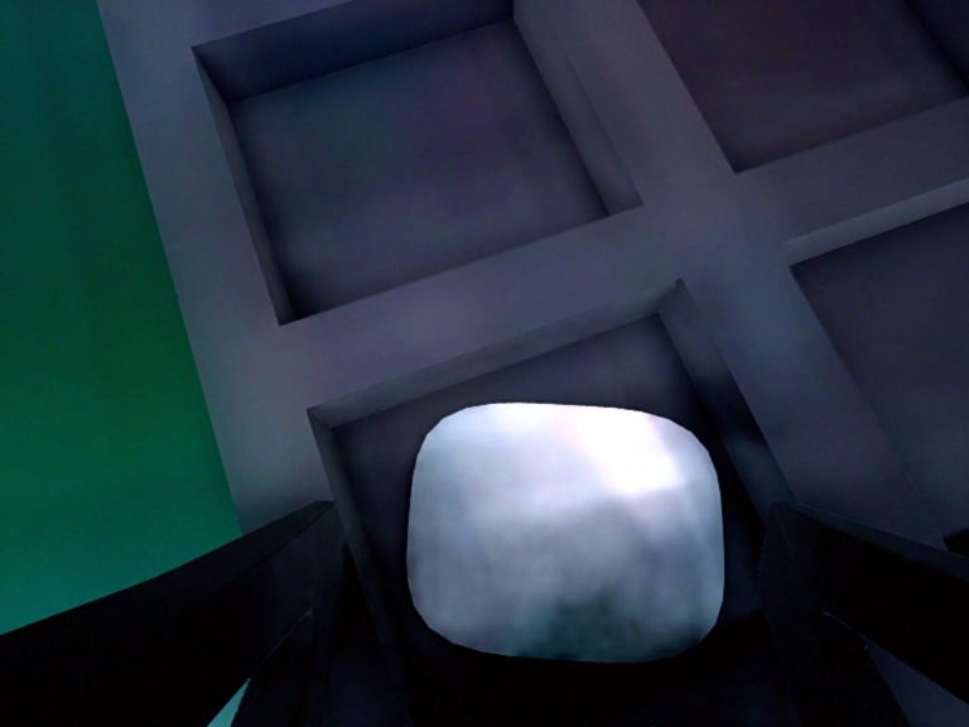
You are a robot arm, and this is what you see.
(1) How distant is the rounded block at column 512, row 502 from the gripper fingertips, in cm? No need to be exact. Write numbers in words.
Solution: two centimetres
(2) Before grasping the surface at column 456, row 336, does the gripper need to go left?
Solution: yes
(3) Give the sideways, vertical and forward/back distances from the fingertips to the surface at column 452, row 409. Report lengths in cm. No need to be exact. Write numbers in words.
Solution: left one centimetre; up one centimetre; forward three centimetres
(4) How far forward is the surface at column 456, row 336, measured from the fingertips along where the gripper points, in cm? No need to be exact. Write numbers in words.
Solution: two centimetres
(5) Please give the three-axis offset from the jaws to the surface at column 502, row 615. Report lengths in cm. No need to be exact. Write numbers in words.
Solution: left one centimetre; down two centimetres; forward one centimetre
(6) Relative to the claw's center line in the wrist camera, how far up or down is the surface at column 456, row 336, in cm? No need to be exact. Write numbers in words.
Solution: up two centimetres
